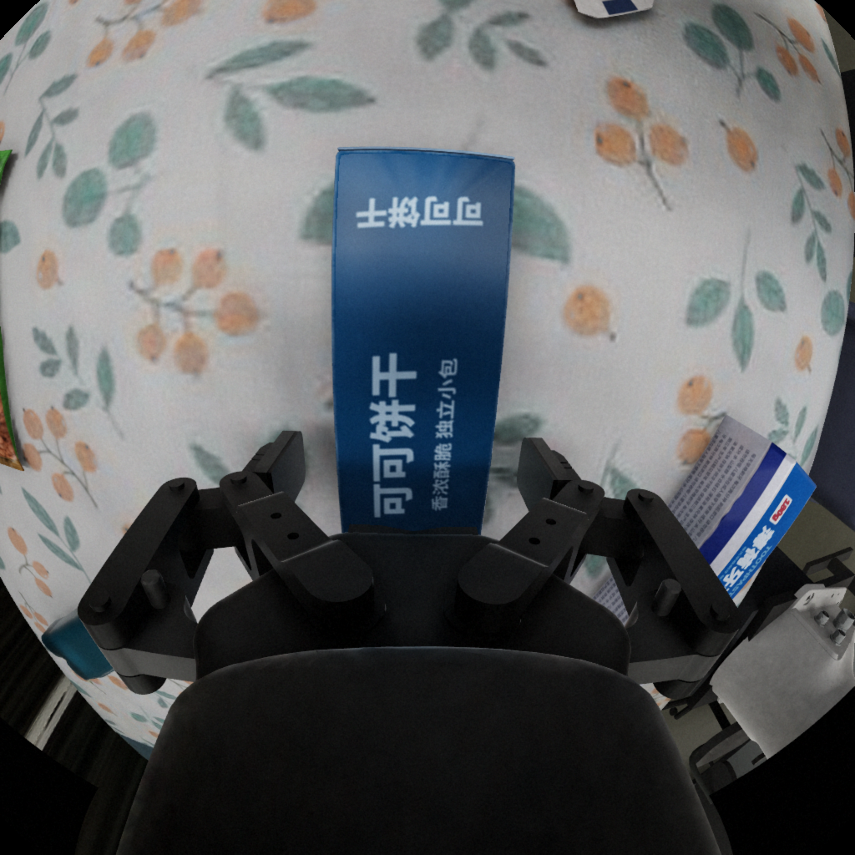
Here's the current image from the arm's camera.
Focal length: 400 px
Q1. Exercise: find the lateral displacement from the fingertips to the spot at pixel [841, 453].
A) left 43.1 cm
B) right 43.1 cm
A1. B)

Q2. Tell me how far into the scene the spot at pixel [841, 453] sits, measured from the camera.
A) 24.7 cm
B) 42.7 cm
A2. A)

Q3. quick one: wrist camera frame, up or down for the fingers to point at the spot at pixel [841, 453]
A) down
B) up
A3. A)

